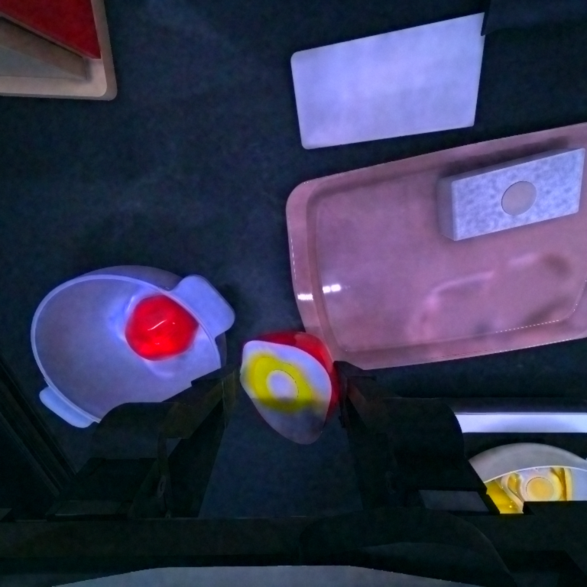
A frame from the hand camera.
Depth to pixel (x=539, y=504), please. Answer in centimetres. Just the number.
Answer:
6.8
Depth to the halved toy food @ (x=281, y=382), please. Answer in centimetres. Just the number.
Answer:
14.4
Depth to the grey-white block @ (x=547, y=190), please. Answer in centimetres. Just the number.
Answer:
17.1
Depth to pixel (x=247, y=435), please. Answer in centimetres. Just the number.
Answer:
28.9
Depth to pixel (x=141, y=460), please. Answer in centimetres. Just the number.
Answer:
8.2
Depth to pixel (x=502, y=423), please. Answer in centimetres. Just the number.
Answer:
22.9
